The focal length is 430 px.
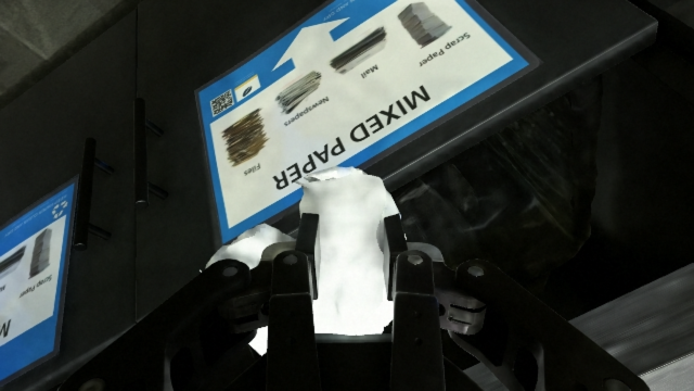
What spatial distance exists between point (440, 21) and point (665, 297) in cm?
27.4

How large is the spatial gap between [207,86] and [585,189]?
0.43 m

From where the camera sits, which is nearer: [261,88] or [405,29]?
[405,29]

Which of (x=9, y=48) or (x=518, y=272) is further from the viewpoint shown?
(x=9, y=48)

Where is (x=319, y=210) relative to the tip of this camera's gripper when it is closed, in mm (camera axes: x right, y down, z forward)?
(-13, -6, -16)

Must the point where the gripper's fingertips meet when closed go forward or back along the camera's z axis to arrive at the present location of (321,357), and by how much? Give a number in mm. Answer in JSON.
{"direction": "back", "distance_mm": 78}

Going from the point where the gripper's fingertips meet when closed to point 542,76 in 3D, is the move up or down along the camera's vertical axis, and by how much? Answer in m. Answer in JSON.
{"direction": "up", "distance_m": 0.096}

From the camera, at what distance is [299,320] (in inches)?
4.31

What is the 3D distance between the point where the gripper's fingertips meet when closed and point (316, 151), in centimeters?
19.1

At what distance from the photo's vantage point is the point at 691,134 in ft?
0.96

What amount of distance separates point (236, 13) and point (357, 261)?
1.586 feet

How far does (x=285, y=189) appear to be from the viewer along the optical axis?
1.190 ft

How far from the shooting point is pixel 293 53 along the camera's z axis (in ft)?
1.48

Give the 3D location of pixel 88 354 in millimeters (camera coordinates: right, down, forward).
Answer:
(-229, 141, 382)

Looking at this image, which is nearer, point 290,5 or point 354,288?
point 354,288

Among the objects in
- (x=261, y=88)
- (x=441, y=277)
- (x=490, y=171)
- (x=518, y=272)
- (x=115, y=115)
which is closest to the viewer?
(x=441, y=277)

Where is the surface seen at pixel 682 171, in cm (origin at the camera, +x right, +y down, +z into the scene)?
(25.3, -1.8, 32.5)

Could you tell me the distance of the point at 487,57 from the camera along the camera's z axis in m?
0.34

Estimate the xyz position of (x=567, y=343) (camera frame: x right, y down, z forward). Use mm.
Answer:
(55, 37, 108)

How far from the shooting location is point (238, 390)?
99 millimetres

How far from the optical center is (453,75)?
0.34 m

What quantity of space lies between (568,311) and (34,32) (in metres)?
1.10

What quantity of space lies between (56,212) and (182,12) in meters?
0.33

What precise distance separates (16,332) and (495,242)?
23.72 inches

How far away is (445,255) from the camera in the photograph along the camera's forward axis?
669mm

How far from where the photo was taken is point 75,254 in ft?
1.51

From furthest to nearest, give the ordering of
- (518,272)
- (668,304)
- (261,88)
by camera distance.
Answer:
(518,272) → (261,88) → (668,304)
